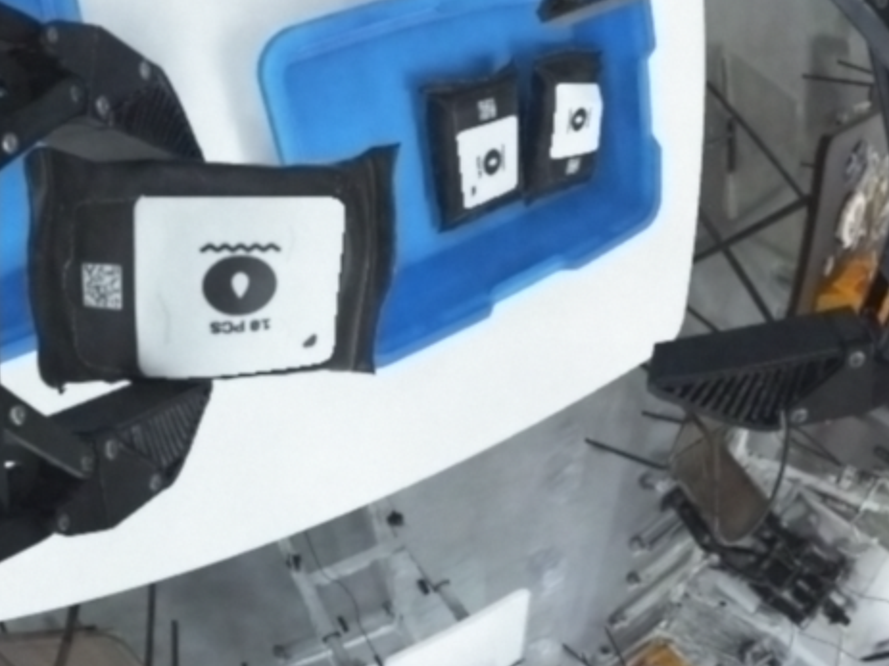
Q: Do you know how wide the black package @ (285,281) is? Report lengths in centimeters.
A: roughly 6.7 centimetres
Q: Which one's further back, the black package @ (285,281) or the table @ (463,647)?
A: The table, by depth.
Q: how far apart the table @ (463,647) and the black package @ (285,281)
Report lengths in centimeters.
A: Best guess: 109.7 centimetres.
